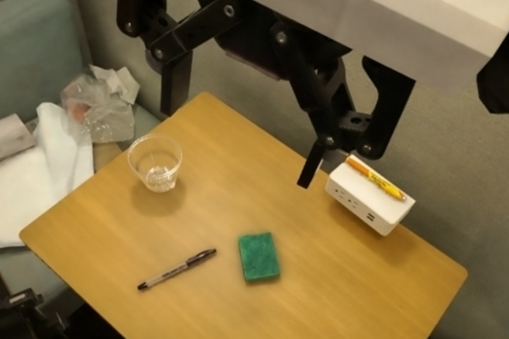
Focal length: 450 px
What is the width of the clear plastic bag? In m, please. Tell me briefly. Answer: Approximately 0.191 meters.
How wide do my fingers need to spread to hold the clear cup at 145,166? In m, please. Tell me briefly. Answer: The clear cup at 145,166: about 0.096 meters.
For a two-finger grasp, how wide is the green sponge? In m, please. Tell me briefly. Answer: Maybe 0.062 meters.
